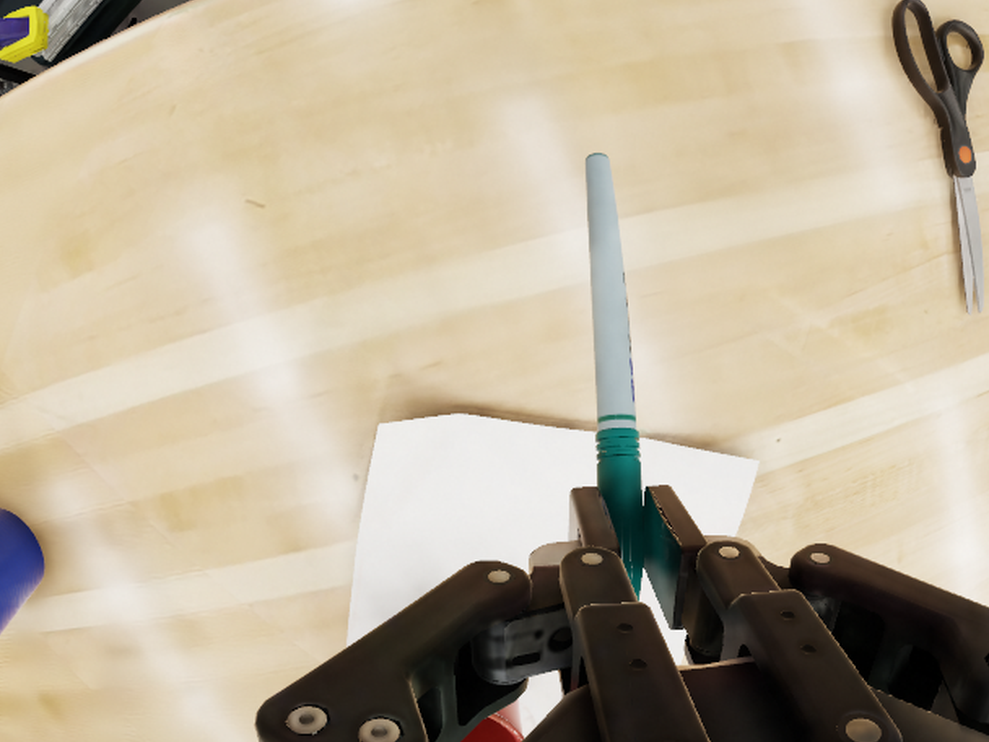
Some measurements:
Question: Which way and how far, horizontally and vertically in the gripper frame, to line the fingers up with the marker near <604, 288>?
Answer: left: 0.2 centimetres, then up: 5.6 centimetres

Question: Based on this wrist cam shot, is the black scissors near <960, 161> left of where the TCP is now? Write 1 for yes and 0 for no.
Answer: 0

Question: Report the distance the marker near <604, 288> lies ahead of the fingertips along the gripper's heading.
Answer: 2.7 centimetres

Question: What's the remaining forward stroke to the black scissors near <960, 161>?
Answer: 16.7 centimetres

